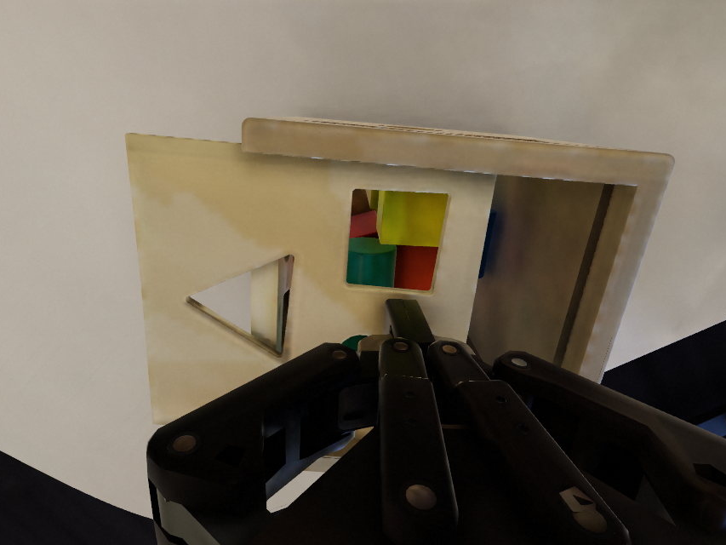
**Question:** The spot at pixel (585,174) — depth?
**Answer:** Maybe 5.6 inches.

**Question:** How far back from the lens is the spot at pixel (425,541)?
**Answer:** 2.5 inches, roughly.

**Question:** From the camera's point of view, is the spot at pixel (576,535) more than 5 inches away? (Y/N)
**Answer:** N

**Question:** What depth would a depth sensor at the camera report for the spot at pixel (675,147)?
**Answer:** Its depth is about 11.2 inches.

**Question:** I need to know: is the spot at pixel (37,365) nearer the camera than the spot at pixel (219,85) is? (Y/N)
**Answer:** N

**Question:** Can you measure the spot at pixel (425,541) to the spot at pixel (585,174)?
**Answer:** Roughly 4.8 inches in a straight line.

